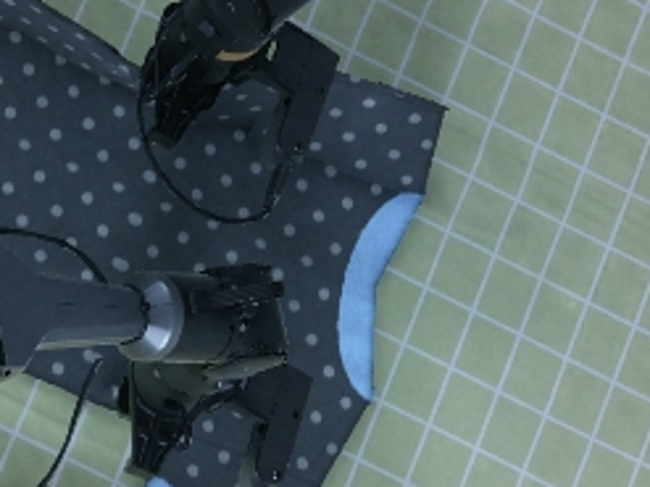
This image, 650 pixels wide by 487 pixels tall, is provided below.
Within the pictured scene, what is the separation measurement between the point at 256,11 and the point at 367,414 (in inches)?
16.44

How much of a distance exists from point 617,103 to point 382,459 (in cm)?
34.3

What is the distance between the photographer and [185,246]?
2916mm

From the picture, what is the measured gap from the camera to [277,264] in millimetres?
2937

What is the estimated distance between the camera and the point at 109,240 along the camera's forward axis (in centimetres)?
289.8

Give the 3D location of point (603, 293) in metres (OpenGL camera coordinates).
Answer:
(0.204, -0.037, -3.024)

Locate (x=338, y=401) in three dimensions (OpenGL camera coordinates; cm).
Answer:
(0.9, -11.2, -292.3)

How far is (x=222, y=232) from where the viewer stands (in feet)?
9.609

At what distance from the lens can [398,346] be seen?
2.956m

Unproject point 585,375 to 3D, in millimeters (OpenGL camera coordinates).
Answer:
(189, -96, -3000)

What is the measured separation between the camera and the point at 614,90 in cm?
307.4

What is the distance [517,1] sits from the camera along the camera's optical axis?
3.065 meters

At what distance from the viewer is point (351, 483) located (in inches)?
114.75

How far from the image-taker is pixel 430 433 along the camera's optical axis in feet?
9.664

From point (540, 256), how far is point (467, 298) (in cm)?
6.9
